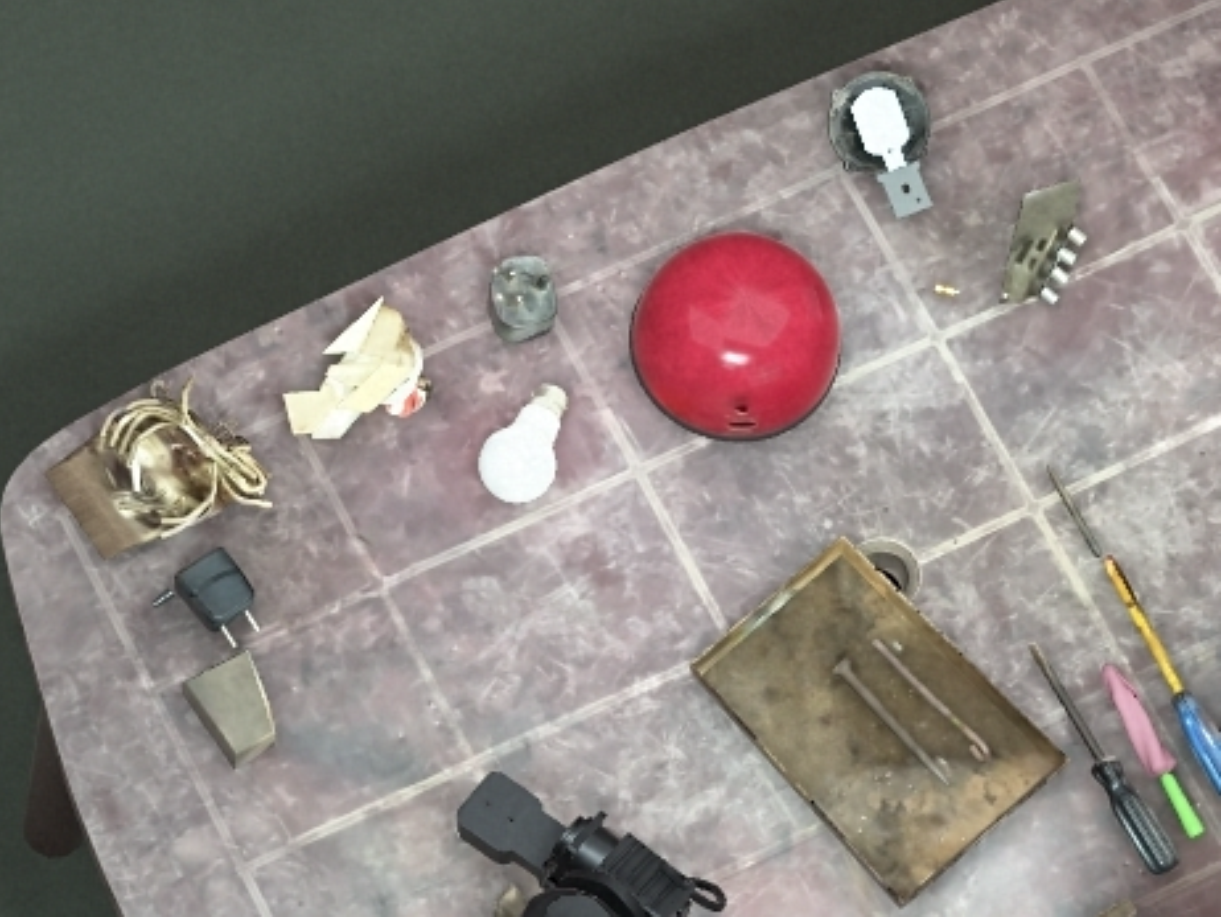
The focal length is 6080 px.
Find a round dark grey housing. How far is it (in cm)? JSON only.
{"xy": [860, 128], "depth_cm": 461.8}
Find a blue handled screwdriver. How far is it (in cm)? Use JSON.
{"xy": [1209, 759], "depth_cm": 445.1}
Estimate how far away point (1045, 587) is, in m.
4.519
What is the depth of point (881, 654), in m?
4.481
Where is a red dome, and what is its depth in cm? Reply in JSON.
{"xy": [733, 323], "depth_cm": 449.8}
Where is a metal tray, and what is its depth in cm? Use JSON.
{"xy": [799, 680], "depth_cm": 447.4}
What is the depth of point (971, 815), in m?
4.440
